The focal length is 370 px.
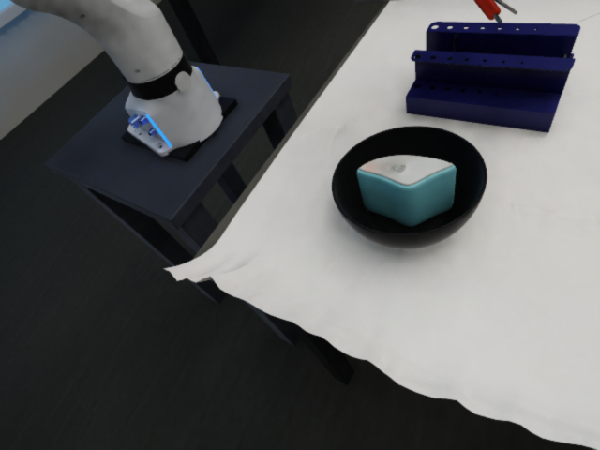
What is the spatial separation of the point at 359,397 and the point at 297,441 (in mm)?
224

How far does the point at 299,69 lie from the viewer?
2192mm

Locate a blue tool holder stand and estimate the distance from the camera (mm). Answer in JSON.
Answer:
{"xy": [520, 82], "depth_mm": 484}

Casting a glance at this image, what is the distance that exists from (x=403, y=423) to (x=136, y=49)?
111.6 cm

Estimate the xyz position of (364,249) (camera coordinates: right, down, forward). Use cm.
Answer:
(7.9, 3.1, 45.9)

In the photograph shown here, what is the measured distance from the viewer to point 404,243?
1.256 feet

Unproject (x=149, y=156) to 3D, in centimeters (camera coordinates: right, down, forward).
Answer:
(-30.6, -14.0, 75.6)

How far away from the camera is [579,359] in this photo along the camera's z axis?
33.7 cm

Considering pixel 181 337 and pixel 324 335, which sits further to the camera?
pixel 181 337

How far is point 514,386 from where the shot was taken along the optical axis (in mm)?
337

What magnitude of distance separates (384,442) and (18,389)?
1.427m

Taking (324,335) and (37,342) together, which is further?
(37,342)

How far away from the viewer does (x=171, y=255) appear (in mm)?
1159

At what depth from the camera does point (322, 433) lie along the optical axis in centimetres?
110.5

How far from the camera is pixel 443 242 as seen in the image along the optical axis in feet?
1.431

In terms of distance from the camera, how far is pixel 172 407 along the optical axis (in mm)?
1271

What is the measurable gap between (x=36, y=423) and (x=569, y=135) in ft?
5.935

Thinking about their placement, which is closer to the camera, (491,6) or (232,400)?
(491,6)
